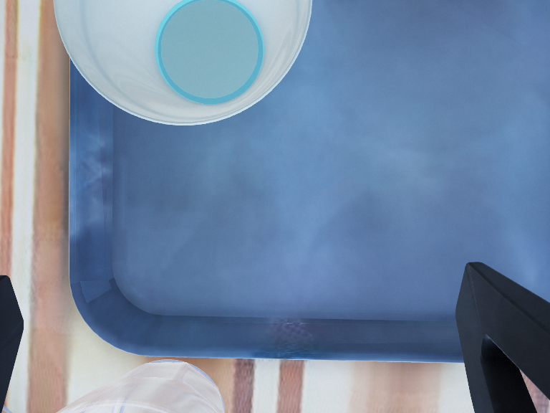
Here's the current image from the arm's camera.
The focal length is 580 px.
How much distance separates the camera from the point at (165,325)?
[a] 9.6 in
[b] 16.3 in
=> [a] 9.6 in
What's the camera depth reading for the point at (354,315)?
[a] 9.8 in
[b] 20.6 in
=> [a] 9.8 in
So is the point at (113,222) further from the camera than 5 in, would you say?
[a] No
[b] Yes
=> [b] Yes
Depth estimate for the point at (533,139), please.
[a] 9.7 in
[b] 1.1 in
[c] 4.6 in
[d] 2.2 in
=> [a] 9.7 in
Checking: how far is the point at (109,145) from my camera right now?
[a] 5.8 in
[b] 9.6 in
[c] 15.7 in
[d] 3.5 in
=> [b] 9.6 in
